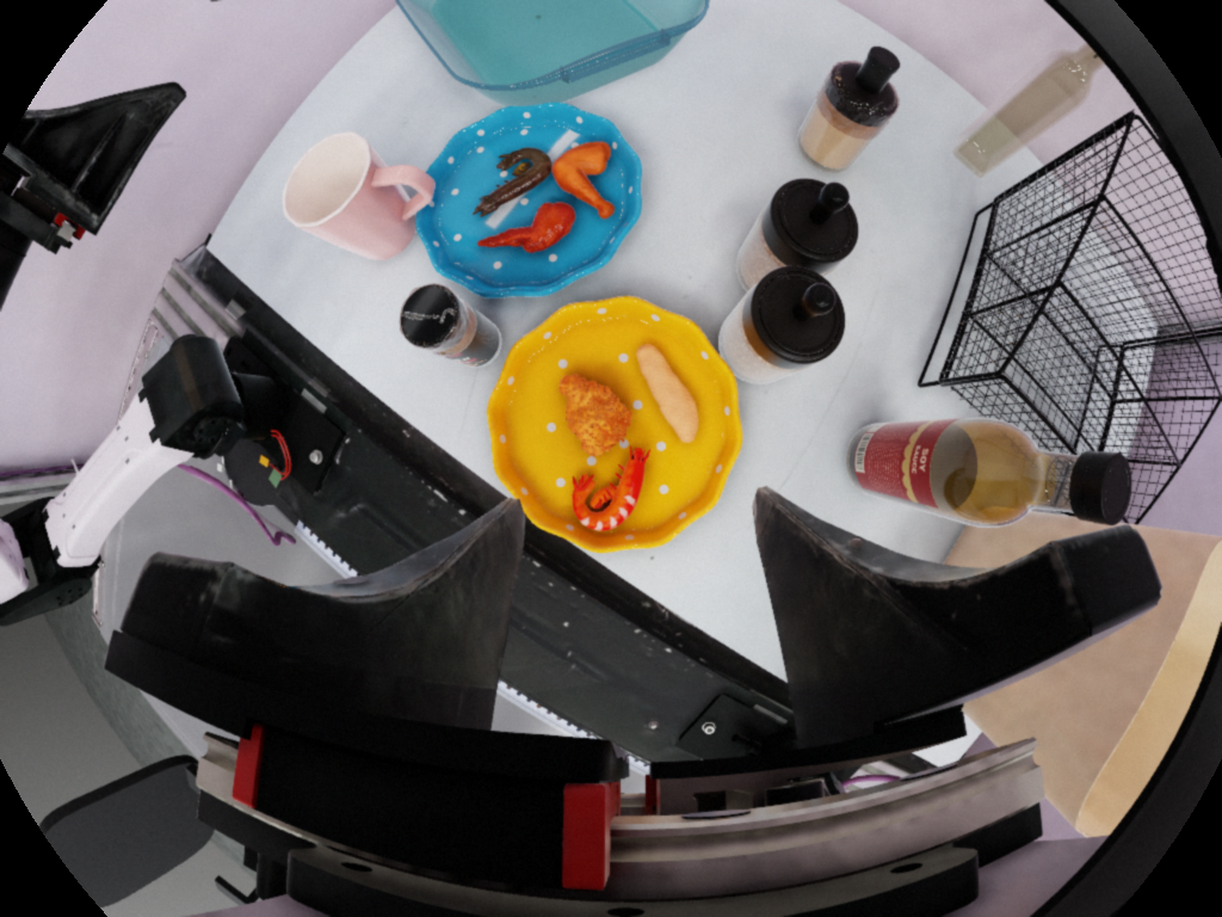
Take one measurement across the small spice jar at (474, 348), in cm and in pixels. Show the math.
Real size: about 4.0 cm
Edge pixels: (465, 365), (490, 320)
Apparent size = sqrt((490 - 465)^2 + (365 - 320)^2) = 51 px
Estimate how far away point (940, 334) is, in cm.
35.1
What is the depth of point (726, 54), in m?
0.345
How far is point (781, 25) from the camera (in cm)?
33.9
